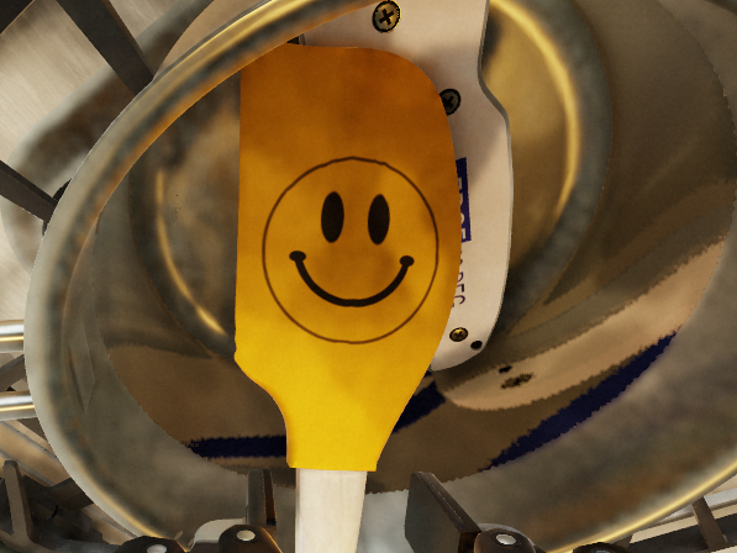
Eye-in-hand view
quick check: the spot at x=682, y=249 or the spatula at pixel x=364, y=288 closer to cam?
spatula at pixel x=364, y=288

Estimate how far from the lens the spot at x=400, y=227 is. Answer in mm. Number only.
159

Is the camera more than 300 mm away from the spot at x=615, y=274?
nope

Measure the spatula at pixel x=364, y=288 to the spot at x=682, y=249, straight line. Answer in mm. Number only.
88

How much distance lies between the spot at x=480, y=133 and the spot at x=256, y=341, point to point, in mm? Number only.
89

depth of the spot at x=627, y=425
Answer in mm. Number only.
180

Estimate the distance that separates the spot at x=400, y=227 and the spot at x=615, y=274. Answer in mm. Number only.
84

Checking: how far is the spot at x=256, y=341 from my camera right now, in mm? Number only.
148

